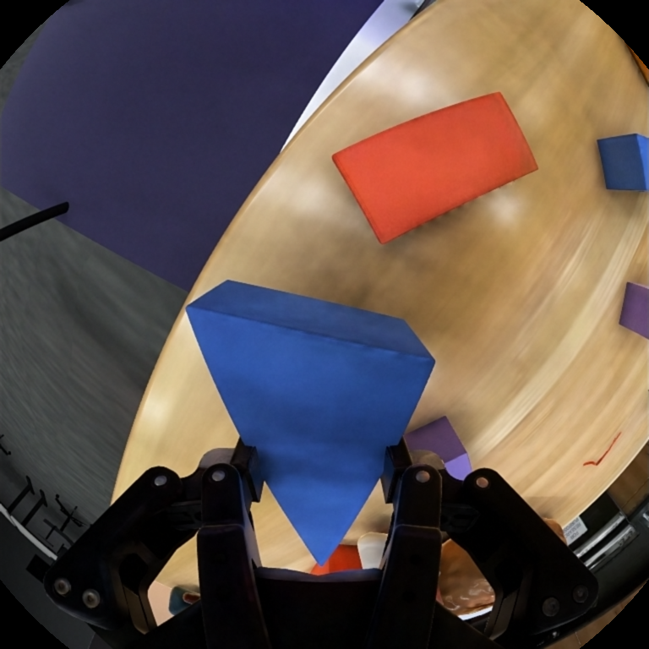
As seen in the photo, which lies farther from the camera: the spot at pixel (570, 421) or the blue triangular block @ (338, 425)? The spot at pixel (570, 421) sits farther back.
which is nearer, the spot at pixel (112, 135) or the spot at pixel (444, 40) The spot at pixel (444, 40) is the nearer one.
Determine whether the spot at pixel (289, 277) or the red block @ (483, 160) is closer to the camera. I'd say the red block @ (483, 160).
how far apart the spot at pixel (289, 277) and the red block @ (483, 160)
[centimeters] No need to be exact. Around 10cm.
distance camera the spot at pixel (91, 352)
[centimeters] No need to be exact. 130cm from the camera.
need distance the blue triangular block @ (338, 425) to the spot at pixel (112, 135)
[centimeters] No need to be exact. roughly 36cm
